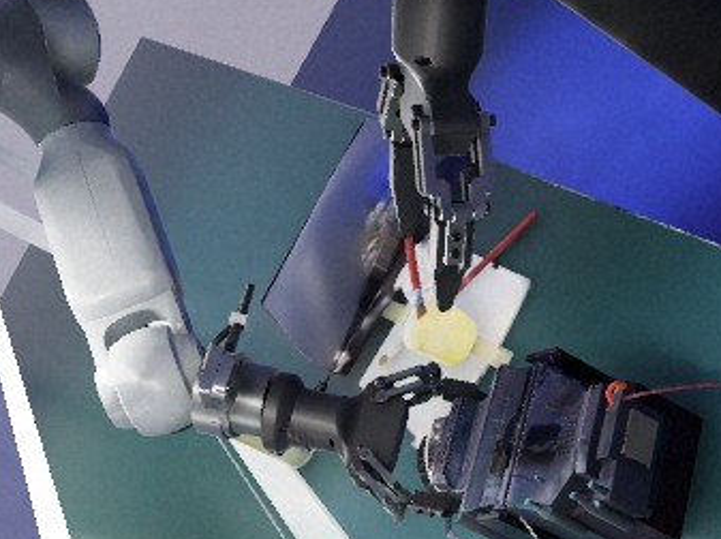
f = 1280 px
| the dark rectangular slab at pixel (328, 285) camera range | 153 cm |
| point (210, 319) camera range | 194 cm |
| the black projector housing at pixel (572, 420) camera range | 92 cm |
